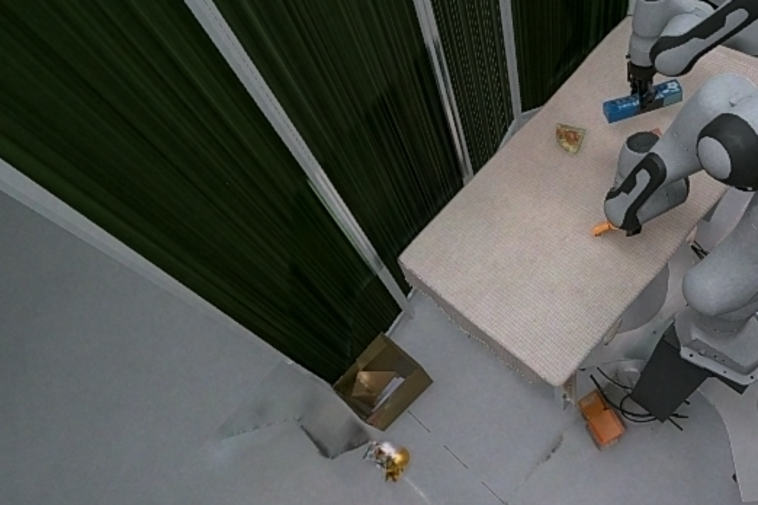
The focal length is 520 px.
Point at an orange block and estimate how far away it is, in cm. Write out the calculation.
Location: (597, 418)
Endpoints: (586, 396), (614, 438)
Span in the image = sqrt((614 - 586)**2 + (438 - 396)**2) = 50 px
Real span ~ 17.1 cm
Depth = focal length * real span / span in the image = 520 * 17.1 / 50 = 177.8 cm
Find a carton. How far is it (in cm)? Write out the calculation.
Location: (394, 382)
Endpoints: (352, 411), (408, 355)
Span in the image = sqrt((408 - 352)**2 + (411 - 355)**2) = 79 px
Real span ~ 30.6 cm
Depth = focal length * real span / span in the image = 520 * 30.6 / 79 = 201.4 cm
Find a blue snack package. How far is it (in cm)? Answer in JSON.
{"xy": [622, 105], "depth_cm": 144.7}
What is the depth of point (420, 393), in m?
2.094
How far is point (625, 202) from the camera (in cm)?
108.1
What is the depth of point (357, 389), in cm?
194.2
